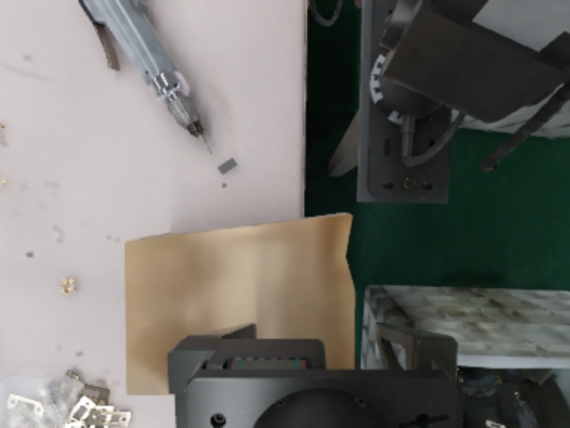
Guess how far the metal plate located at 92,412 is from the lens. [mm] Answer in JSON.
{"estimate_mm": 300}
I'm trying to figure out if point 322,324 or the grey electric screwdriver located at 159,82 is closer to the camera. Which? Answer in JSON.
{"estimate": "point 322,324"}
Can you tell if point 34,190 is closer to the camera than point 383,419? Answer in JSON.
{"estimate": false}
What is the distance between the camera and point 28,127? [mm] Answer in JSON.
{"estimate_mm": 301}
